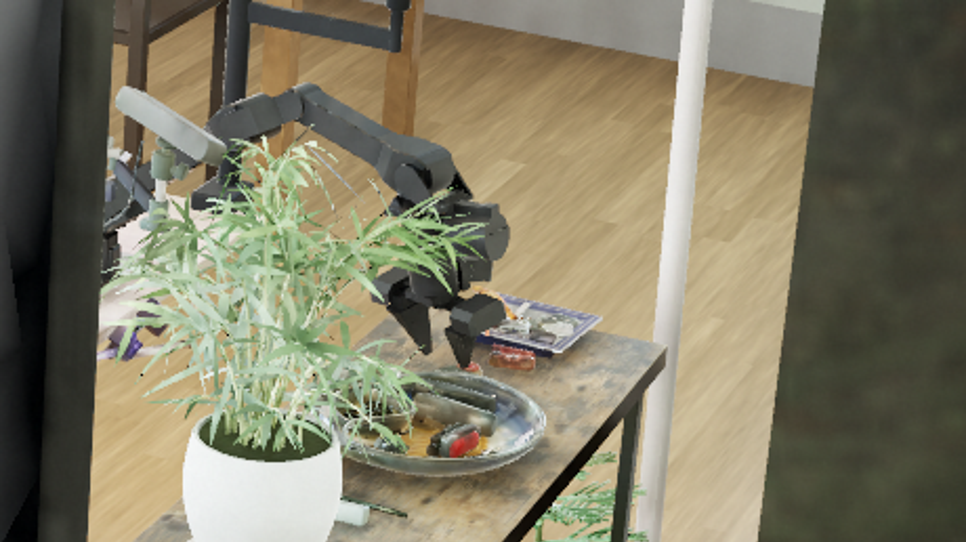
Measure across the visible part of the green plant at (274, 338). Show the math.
True span ≈ 34.6 cm
Edge pixels: (148, 235), (405, 446)
Apparent span = √((405 - 148)² + (446 - 235)²) = 333 px
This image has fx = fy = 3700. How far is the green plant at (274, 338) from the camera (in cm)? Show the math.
Depth = focal length × true span / apparent span = 3700 × 34.6 / 333 = 384.4 cm
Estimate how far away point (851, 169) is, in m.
4.878
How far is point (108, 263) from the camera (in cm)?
470.0
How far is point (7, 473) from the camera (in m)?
2.718
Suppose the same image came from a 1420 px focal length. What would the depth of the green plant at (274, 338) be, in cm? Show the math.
Depth = focal length × true span / apparent span = 1420 × 34.6 / 333 = 147.5 cm
